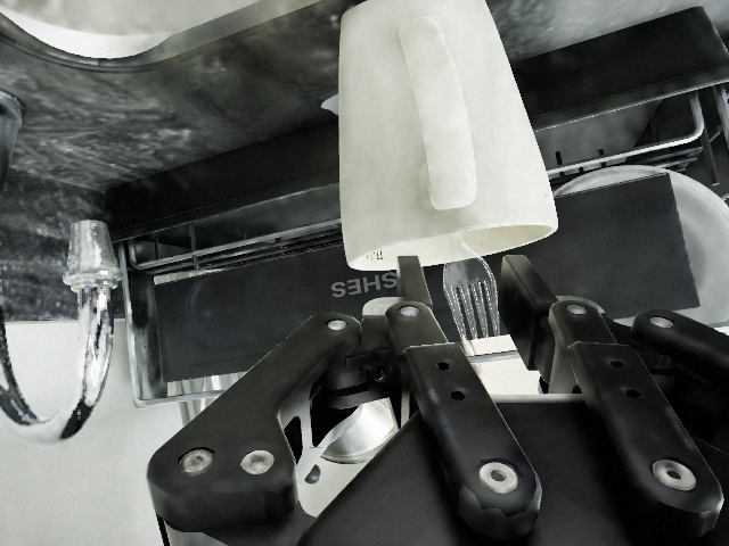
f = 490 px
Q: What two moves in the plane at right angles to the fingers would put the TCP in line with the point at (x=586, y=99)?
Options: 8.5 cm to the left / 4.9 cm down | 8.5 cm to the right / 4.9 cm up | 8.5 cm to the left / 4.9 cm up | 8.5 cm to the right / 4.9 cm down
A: 8.5 cm to the right / 4.9 cm up
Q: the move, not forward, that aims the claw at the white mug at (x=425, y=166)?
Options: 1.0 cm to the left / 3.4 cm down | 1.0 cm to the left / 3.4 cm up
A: 1.0 cm to the left / 3.4 cm up
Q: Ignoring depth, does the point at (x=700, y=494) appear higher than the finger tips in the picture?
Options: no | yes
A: no
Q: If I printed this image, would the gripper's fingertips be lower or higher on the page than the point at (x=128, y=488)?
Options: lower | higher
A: higher
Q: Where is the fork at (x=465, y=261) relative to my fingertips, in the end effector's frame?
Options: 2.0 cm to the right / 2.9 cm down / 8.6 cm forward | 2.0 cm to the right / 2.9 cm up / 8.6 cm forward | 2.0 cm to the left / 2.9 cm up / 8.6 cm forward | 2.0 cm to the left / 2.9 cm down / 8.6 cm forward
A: 2.0 cm to the right / 2.9 cm down / 8.6 cm forward
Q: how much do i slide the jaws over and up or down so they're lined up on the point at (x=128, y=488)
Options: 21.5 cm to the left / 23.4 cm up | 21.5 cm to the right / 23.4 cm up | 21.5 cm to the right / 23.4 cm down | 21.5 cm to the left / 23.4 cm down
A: 21.5 cm to the left / 23.4 cm down
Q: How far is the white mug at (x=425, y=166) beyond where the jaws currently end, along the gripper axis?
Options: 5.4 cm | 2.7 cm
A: 2.7 cm
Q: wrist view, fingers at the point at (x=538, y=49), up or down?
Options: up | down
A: up
